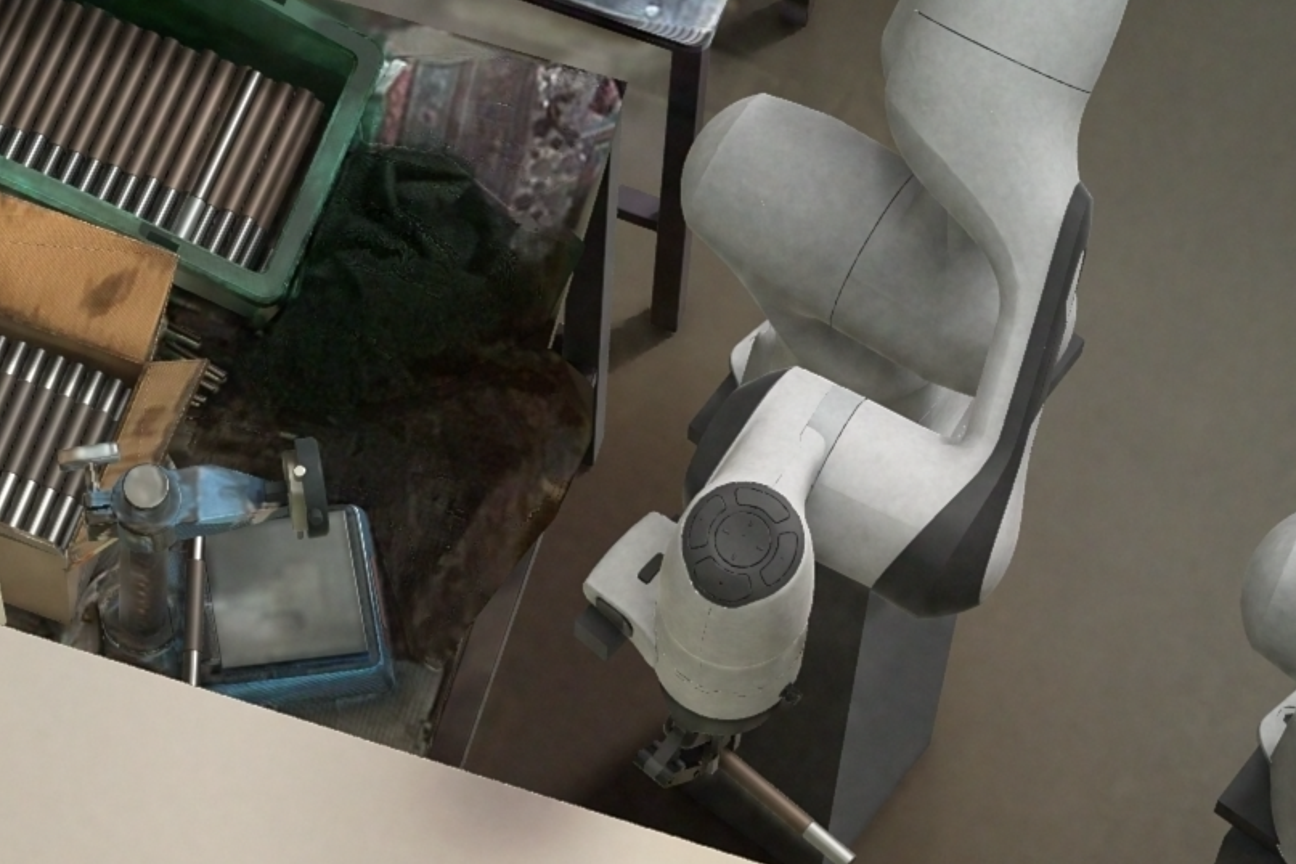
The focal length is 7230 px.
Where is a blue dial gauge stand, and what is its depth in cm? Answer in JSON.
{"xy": [304, 588], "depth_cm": 463.8}
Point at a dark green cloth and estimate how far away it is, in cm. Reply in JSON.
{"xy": [362, 315], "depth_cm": 471.1}
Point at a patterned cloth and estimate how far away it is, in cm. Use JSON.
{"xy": [506, 143], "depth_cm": 476.2}
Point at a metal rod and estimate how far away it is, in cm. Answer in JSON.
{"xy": [765, 794], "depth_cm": 434.9}
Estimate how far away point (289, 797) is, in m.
3.933
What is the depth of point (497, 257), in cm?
471.5
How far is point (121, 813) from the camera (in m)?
3.932
